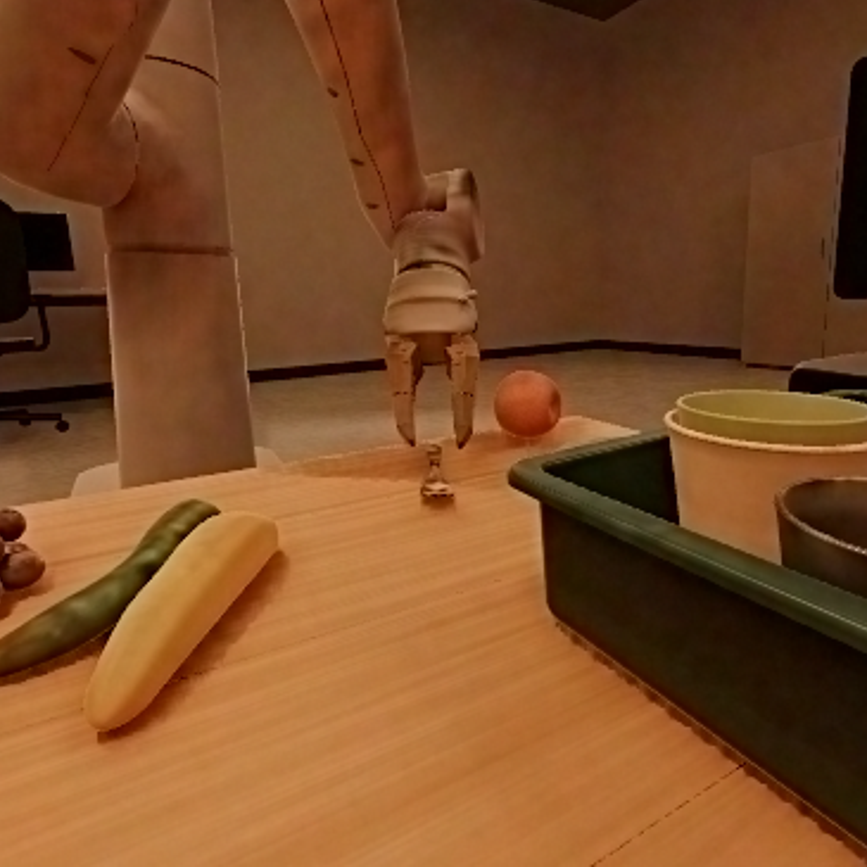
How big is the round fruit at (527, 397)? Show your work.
Real size ≈ 7.2 cm
Opposite edges: (527, 371), (527, 438)
Size in pixels = 438 - 371 = 67 px
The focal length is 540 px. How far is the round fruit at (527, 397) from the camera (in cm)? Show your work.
Distance from the camera = focal length · real size / size in pixels = 540 · 7.2 / 67 = 58.0 cm
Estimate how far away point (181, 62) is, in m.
0.641
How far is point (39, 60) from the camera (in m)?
0.471
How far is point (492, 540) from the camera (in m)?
0.351
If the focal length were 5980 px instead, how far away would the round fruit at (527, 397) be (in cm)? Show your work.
Distance from the camera = focal length · real size / size in pixels = 5980 · 7.2 / 67 = 642.6 cm
